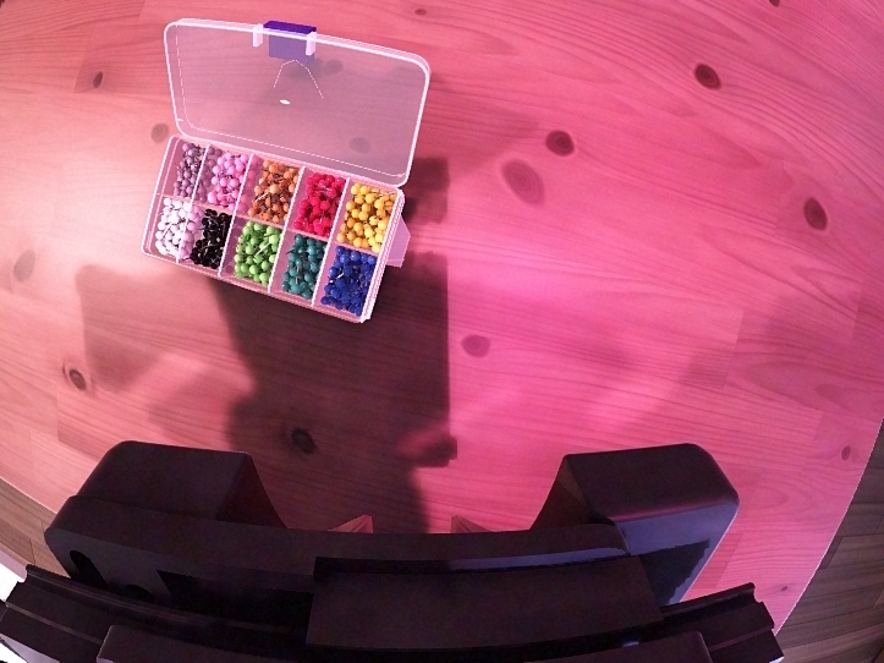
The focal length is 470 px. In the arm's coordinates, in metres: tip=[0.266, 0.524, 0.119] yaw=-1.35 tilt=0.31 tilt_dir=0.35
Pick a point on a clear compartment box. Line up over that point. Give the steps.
Clear compartment box: at (280, 115)
Going straight down, the gripper lands at: (419, 433)
Error right in the image ≈ -0.062 m
Error up in the image ≈ 0.154 m
Image right, in the arm's axes = (cos(yaw), sin(yaw)) = (cos(-1.35), sin(-1.35)) = (0.219, -0.976)
Image up, in the arm's axes = (-sin(yaw), cos(yaw)) = (0.976, 0.219)
Move = error right × image right + error up × image up = -0.062 × (0.219, -0.976) + 0.154 × (0.976, 0.219) = (0.137, 0.094) m
Target = tip + move = (0.266, 0.524) + (0.137, 0.094) = (0.403, 0.618) m
Distance to move = √(0.137² + 0.094²) = 0.166 m
Lined up before the move (within 0.02 m)? 0.166 ≥ 0.02, so no
